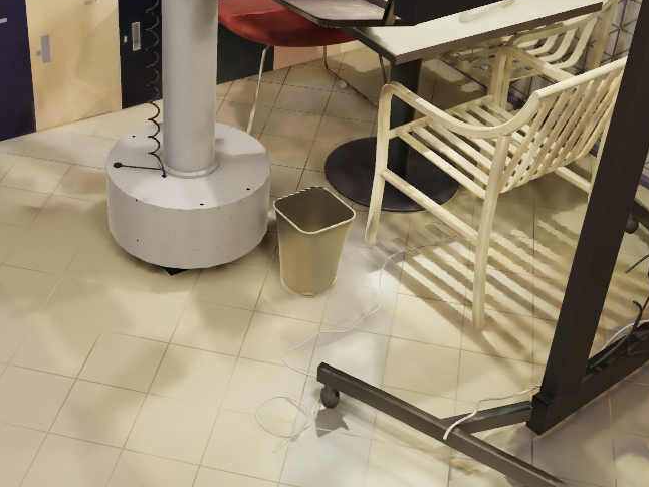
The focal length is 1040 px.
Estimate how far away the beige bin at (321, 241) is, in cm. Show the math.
Real size ≈ 32.9 cm
Edges: (311, 186), (323, 296)
Size in the image = √((323 − 311)² + (296 − 186)²) = 111 px
Distance = focal length × real size / size in the image = 1040 × 32.9 / 111 = 308.3 cm
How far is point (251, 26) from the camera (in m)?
3.542
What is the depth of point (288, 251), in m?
3.053
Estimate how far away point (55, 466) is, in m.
2.555
